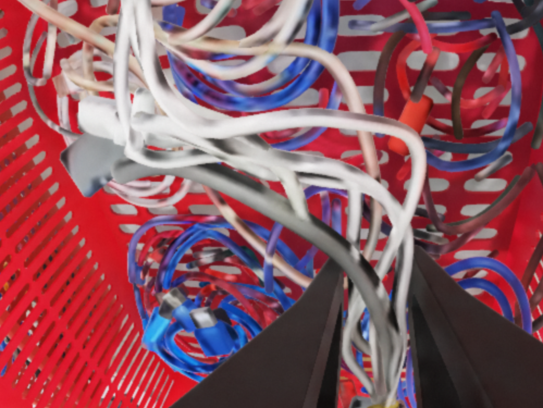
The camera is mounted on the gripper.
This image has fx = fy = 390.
**In terms of distance to the camera, which is greater: the blue cable @ <214, 330> or pixel <542, 394>?**
the blue cable @ <214, 330>

**Calculate the distance from pixel <533, 261> to the blue cable @ <214, 330>. (Unit: inches)**
4.6 inches

**From where the camera sits, does pixel <300, 268> lie nearer than pixel <195, 61>?**
no

**What's the depth to pixel <236, 100>, in inches?**
5.1 inches

